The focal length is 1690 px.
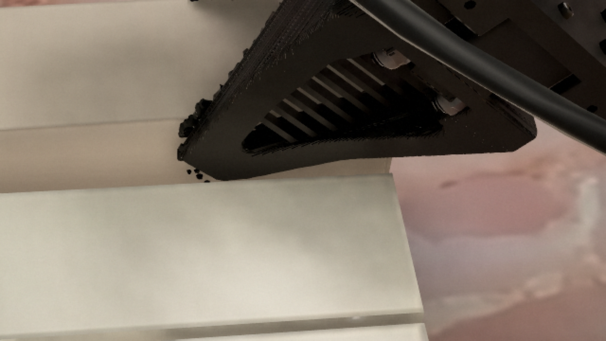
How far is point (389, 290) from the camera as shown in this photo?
36.5 cm

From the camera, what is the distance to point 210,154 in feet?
1.30

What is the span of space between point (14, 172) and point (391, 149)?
89 mm

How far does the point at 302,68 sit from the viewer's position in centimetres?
36.3

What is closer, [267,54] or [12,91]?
[267,54]

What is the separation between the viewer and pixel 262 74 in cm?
36.8

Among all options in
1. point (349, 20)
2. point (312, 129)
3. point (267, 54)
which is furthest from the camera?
point (312, 129)

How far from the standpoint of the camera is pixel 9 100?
15.43 inches

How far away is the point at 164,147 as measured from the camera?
398 mm

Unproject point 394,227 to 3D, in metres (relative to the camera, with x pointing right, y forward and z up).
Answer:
(0.020, 0.376, -0.013)

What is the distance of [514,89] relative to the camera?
28.5cm

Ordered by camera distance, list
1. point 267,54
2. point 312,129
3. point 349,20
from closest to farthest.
point 349,20 → point 267,54 → point 312,129

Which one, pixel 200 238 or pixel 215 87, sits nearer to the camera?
pixel 200 238

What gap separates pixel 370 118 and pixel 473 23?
6.1 cm

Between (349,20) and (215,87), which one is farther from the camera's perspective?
(215,87)

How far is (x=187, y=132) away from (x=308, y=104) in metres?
0.03

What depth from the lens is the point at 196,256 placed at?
1.206 ft

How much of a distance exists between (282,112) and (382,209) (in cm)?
3.2

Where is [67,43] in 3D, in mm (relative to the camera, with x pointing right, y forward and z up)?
(-56, 405, 31)

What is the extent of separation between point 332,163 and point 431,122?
0.04m

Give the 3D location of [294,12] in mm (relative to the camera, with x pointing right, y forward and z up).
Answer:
(-2, 358, 33)

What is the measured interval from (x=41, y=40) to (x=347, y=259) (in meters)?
0.10

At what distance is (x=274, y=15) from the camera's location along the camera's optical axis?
0.37m
